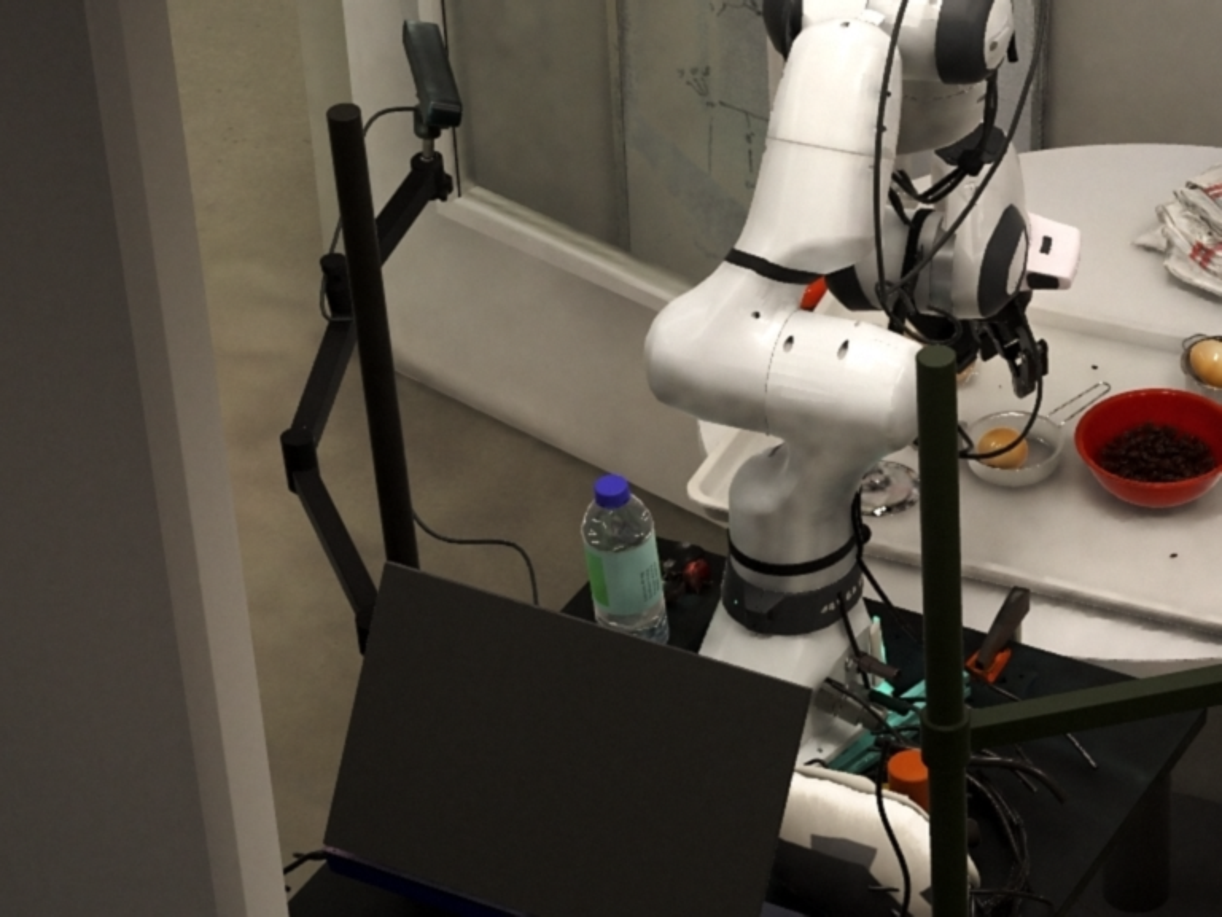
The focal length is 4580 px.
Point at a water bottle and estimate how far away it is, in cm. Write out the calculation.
Position in the image: (605, 529)
Edges: (587, 566), (658, 555)
Size in pixels = √((658 − 587)² + (566 − 555)²) = 72 px
Actual size ≈ 6.5 cm
Depth = focal length × actual size ÷ size in pixels = 4580 × 6.5 ÷ 72 = 413.5 cm
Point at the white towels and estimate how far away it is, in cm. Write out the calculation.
Position in the image: (1192, 247)
Edges: (1172, 273), (1206, 224)
Size in pixels = √((1206 − 1172)² + (273 − 224)²) = 60 px
Actual size ≈ 6.2 cm
Depth = focal length × actual size ÷ size in pixels = 4580 × 6.2 ÷ 60 = 473.3 cm
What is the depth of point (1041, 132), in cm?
542.9
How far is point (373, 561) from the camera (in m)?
5.720
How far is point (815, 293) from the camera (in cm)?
480.4
